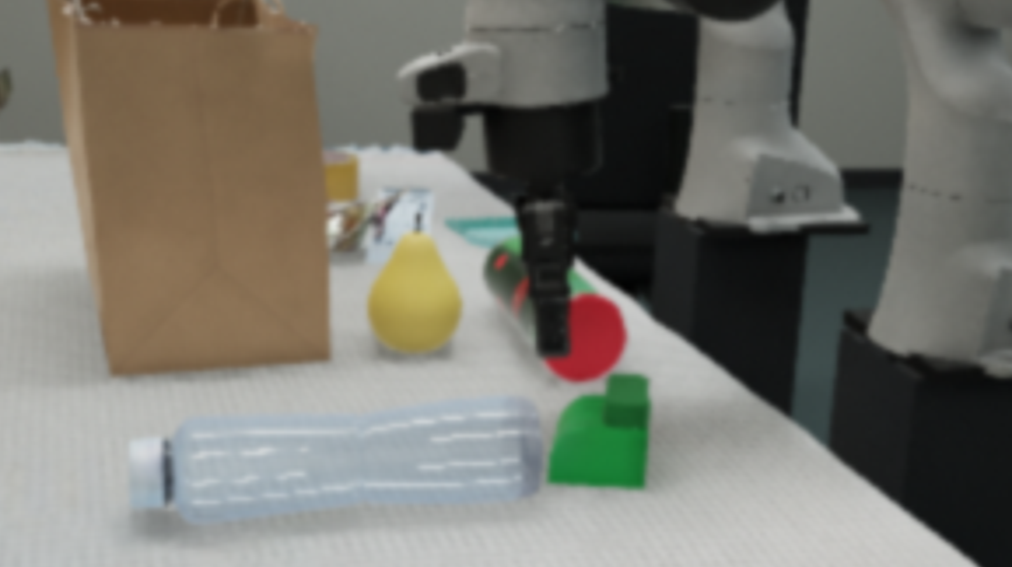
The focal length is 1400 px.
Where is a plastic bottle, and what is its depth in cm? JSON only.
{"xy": [225, 488], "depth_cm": 77.7}
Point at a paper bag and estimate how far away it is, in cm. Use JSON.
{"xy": [204, 134], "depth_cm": 99.5}
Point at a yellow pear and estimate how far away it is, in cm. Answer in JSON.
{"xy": [425, 292], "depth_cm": 109.4}
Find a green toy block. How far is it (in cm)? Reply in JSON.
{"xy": [604, 421], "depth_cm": 89.0}
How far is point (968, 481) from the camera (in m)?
1.21
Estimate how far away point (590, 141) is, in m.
0.89
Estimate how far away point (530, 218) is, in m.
0.85
